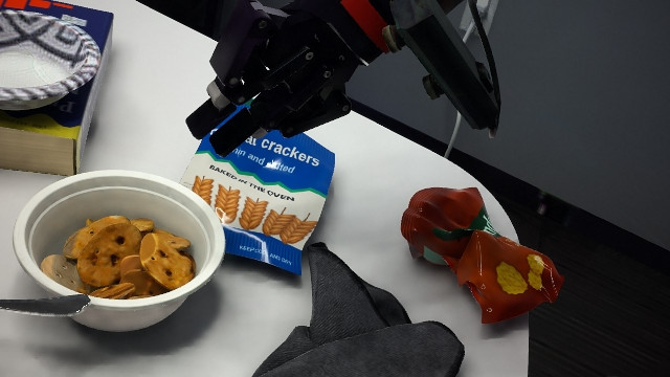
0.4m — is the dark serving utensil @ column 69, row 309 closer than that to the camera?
No.
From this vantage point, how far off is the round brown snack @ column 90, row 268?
The camera is 0.688m from the round brown snack @ column 90, row 268.
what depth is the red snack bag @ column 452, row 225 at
That's 0.817m.
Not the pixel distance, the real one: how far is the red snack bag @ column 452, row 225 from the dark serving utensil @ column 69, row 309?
Estimated: 0.355m.
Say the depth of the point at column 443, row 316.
About 0.773m from the camera.
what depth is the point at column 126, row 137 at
It's 0.884m away.
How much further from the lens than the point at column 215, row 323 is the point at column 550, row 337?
The gap is 1.150m.
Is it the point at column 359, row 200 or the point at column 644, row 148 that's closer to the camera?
It's the point at column 359, row 200.
